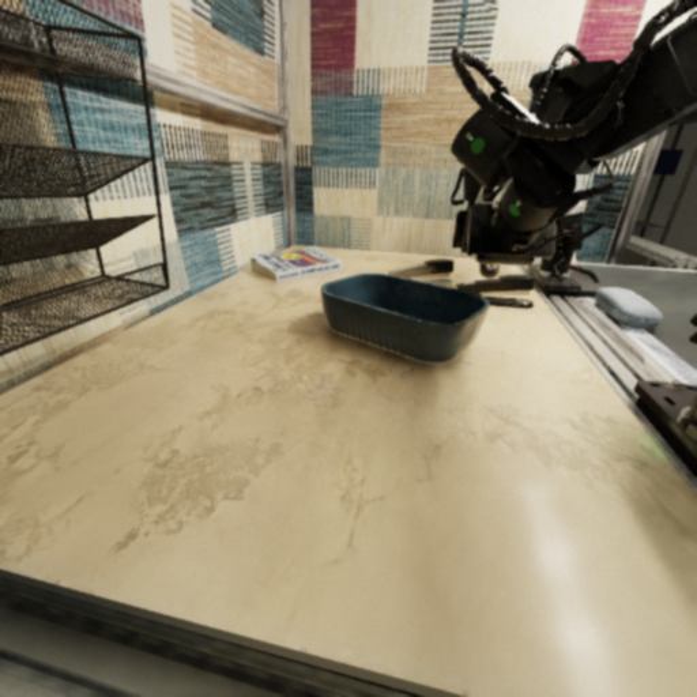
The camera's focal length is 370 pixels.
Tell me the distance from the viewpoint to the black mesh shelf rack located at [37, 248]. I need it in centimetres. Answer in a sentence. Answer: It's 42 cm away.
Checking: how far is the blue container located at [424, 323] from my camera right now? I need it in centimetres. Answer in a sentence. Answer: It's 47 cm away.
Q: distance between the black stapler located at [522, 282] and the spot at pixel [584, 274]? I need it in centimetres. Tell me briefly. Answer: Somewhere around 34 cm.
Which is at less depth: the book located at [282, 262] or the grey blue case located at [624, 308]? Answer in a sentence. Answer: The grey blue case is the nearer one.
